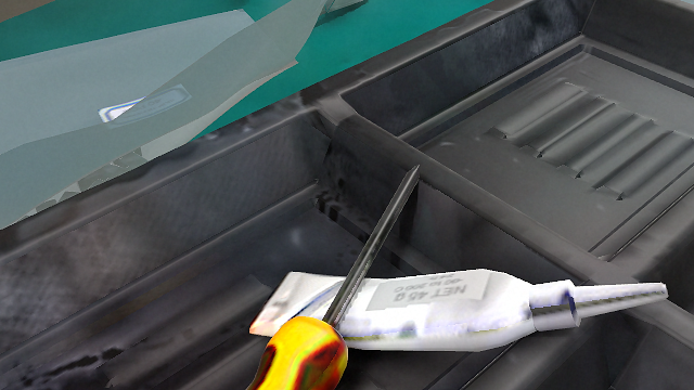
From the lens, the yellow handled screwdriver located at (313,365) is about twenty-four centimetres away.
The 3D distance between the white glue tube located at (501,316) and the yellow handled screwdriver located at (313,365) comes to six centimetres.
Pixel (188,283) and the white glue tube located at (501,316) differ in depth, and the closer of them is the white glue tube located at (501,316).
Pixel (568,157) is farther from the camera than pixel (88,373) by ten centimetres.
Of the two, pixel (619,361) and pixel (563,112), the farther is pixel (563,112).
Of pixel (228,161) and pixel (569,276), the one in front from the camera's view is pixel (569,276).
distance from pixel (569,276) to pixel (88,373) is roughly nineteen centimetres
